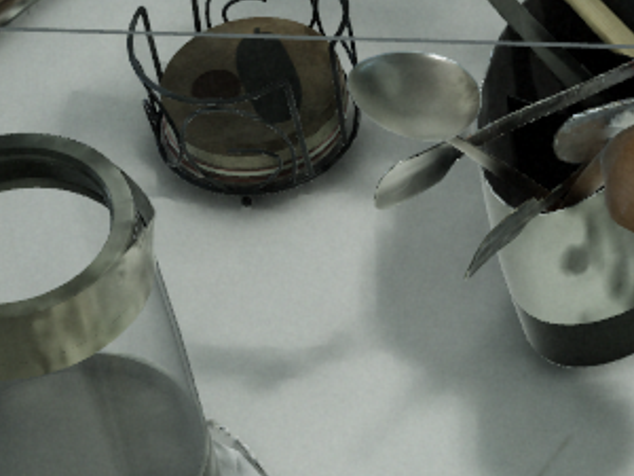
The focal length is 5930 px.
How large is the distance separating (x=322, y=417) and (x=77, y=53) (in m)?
0.322

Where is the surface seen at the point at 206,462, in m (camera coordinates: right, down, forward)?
(-0.056, 0.113, 2.984)

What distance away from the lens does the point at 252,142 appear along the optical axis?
10.435 feet

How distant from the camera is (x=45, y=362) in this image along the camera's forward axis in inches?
112.44

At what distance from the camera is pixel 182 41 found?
3301mm

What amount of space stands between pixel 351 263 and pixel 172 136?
0.431ft

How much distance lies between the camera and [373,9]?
3299 mm

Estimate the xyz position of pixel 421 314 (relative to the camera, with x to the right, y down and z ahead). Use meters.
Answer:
(0.055, 0.040, 3.131)

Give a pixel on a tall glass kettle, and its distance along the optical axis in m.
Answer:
[17, 252], 2.990 m

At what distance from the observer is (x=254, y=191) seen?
125.74 inches

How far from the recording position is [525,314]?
3.066 meters

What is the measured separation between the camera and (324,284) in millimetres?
3156

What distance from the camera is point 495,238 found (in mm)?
2948

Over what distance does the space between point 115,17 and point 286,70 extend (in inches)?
5.76
